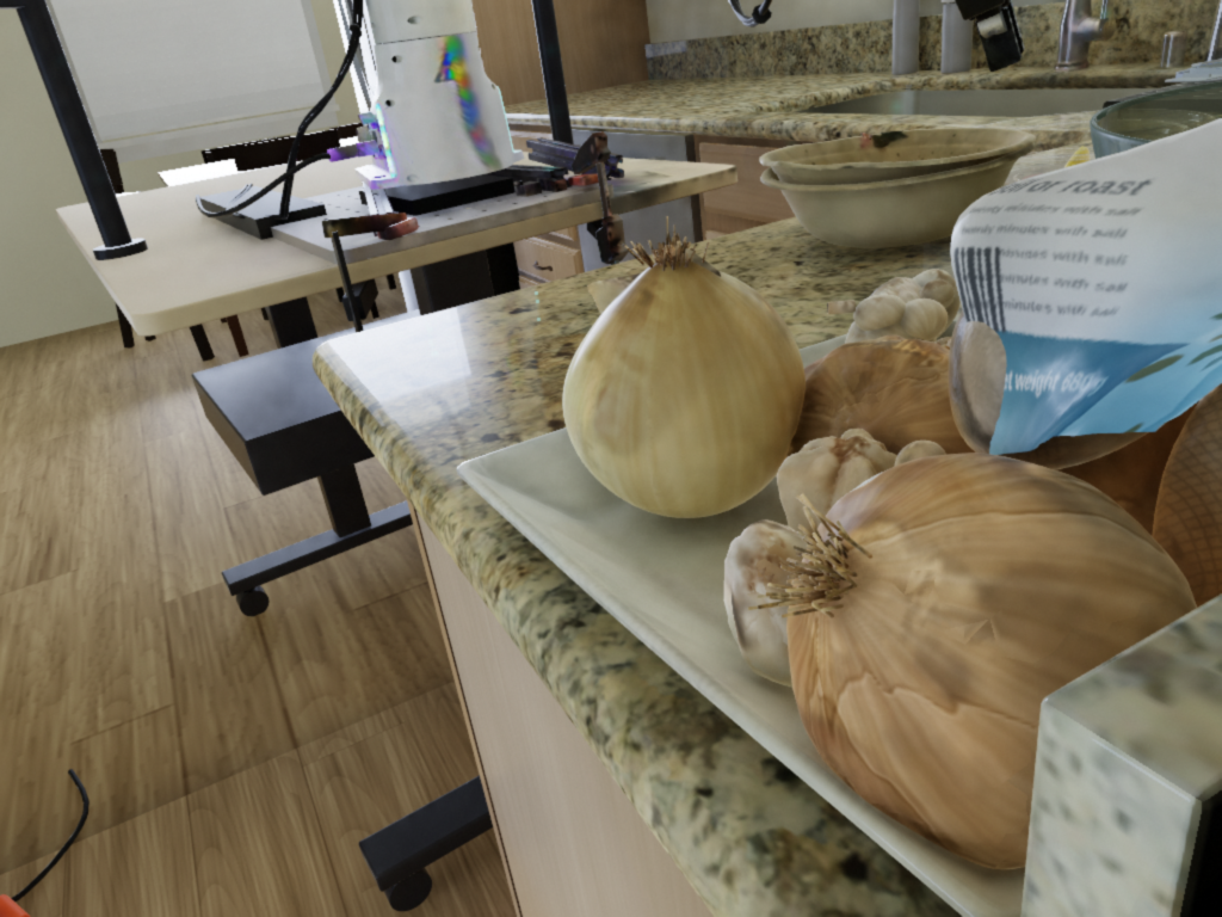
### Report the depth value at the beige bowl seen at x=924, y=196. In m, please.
Roughly 0.644 meters.

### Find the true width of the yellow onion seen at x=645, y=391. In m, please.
That'd be about 0.095 meters.

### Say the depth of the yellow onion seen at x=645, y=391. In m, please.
Depth: 0.309 meters.

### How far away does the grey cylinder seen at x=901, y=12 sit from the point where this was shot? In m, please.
About 1.914 meters from the camera.

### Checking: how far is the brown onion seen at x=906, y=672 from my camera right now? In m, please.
The brown onion seen at x=906, y=672 sits about 0.177 meters away.

